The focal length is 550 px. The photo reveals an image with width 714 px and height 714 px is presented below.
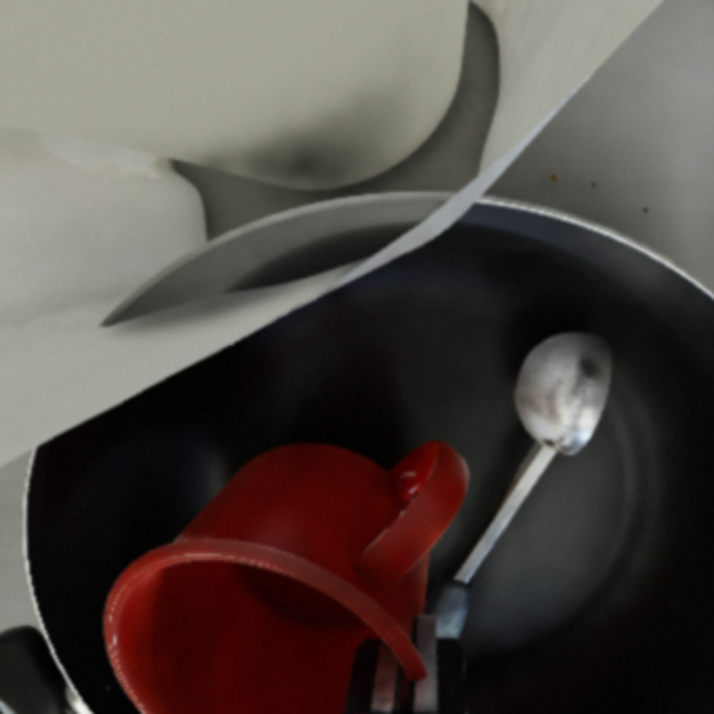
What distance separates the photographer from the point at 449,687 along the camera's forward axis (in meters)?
0.111

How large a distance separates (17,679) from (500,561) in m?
0.208

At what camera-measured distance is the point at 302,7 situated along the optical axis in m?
0.058

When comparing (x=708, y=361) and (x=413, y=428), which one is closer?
(x=708, y=361)

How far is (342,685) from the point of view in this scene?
16.6cm

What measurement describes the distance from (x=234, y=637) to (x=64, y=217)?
5.85 inches

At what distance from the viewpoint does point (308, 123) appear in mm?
103

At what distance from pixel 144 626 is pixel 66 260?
10.2 centimetres

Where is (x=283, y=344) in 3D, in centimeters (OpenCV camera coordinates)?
(-2.9, -0.5, 21.7)

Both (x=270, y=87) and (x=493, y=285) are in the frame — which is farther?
(x=493, y=285)

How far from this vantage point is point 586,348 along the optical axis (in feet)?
0.554

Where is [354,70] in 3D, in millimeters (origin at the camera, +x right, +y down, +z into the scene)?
(-2, -50, 87)

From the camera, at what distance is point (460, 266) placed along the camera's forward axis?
196 mm

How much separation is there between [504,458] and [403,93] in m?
0.150

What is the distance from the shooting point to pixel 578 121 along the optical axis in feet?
0.613

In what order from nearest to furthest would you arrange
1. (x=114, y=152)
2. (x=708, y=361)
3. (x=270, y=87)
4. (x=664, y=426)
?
(x=270, y=87) < (x=708, y=361) < (x=114, y=152) < (x=664, y=426)

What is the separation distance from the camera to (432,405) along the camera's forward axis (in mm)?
215
